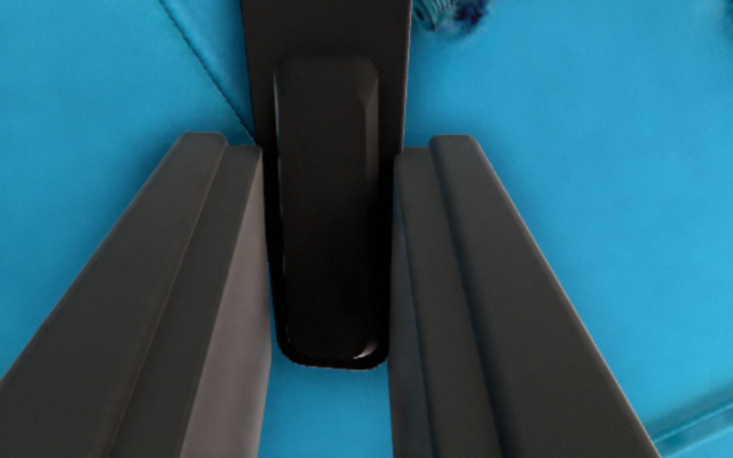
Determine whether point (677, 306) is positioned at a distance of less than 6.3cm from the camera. no
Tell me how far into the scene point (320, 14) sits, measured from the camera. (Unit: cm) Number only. 6.7
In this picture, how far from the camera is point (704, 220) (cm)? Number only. 8.6
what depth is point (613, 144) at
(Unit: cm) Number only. 8.2
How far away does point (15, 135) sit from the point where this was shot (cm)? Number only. 7.8
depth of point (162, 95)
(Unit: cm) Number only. 7.7
